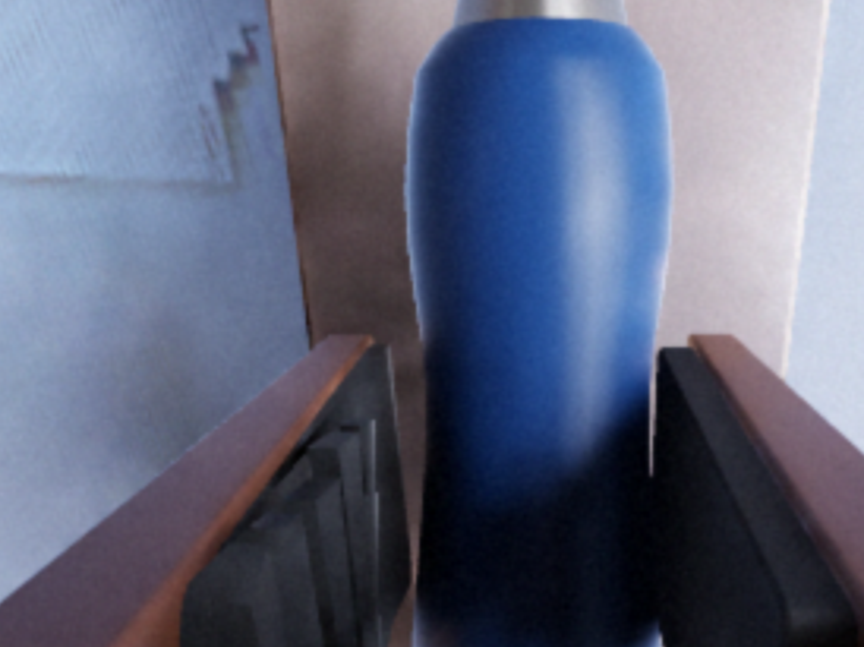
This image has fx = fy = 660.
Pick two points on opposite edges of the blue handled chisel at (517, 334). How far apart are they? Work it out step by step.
Real size ≈ 1.9 cm
Edge pixels: (419, 334), (655, 334)
Apparent size = 655 - 419 = 236 px
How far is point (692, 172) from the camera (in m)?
0.08
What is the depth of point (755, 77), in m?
0.07
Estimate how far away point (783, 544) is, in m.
0.03
